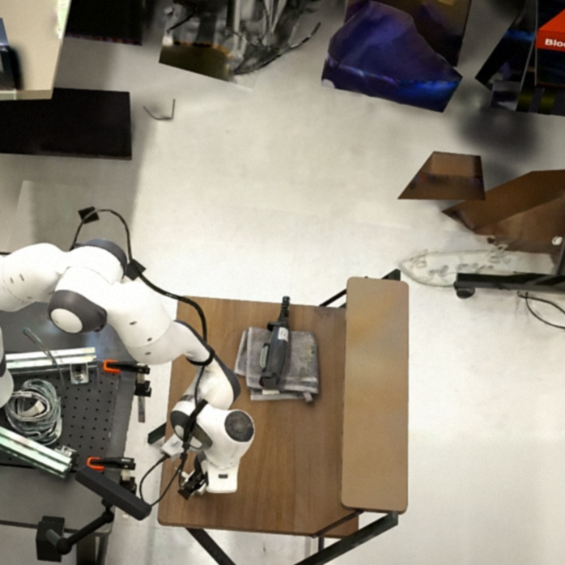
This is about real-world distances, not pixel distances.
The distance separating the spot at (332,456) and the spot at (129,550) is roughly 85 cm.
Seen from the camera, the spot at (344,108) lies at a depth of 599 cm.
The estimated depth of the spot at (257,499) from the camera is 432 cm.
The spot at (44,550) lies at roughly 420 cm from the camera.
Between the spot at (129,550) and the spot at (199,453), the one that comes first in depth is the spot at (199,453).
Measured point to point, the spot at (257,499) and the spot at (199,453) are 25 cm apart.
